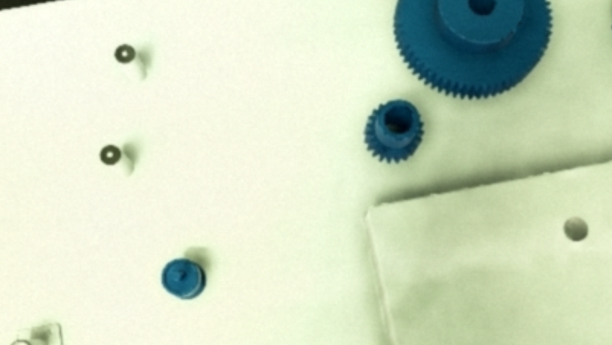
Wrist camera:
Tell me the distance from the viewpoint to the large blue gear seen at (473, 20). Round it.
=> Maybe 24 centimetres.
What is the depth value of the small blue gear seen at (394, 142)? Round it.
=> It's roughly 23 centimetres from the lens.
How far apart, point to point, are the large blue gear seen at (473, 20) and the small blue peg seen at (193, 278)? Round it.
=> roughly 14 centimetres
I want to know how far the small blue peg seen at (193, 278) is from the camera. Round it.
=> It's about 22 centimetres away.
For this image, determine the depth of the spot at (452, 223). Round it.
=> 23 centimetres, roughly.
